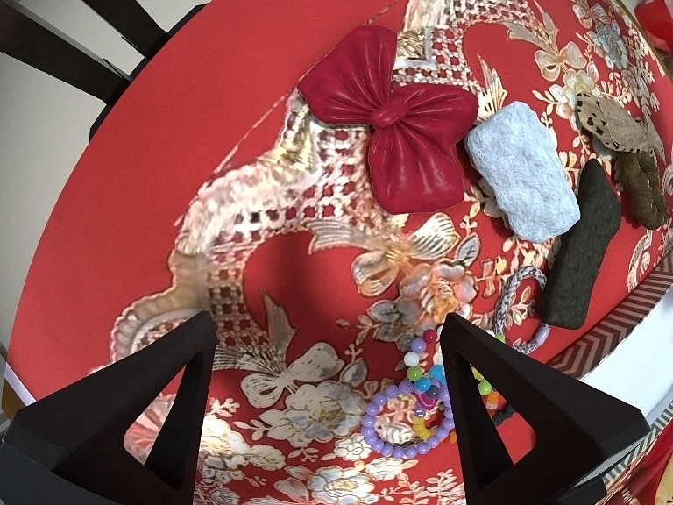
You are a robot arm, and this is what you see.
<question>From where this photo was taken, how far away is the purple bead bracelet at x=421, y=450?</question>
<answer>Approximately 7.2 inches.</answer>
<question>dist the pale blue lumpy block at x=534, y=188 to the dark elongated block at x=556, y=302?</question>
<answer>Approximately 3.2 inches.</answer>
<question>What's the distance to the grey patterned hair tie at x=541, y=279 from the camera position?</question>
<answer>Approximately 7.1 inches.</answer>
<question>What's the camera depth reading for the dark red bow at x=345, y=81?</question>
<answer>Approximately 6.1 inches.</answer>
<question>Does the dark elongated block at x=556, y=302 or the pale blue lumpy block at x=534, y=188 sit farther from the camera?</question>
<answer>The dark elongated block.</answer>
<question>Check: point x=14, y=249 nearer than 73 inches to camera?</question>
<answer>Yes.</answer>
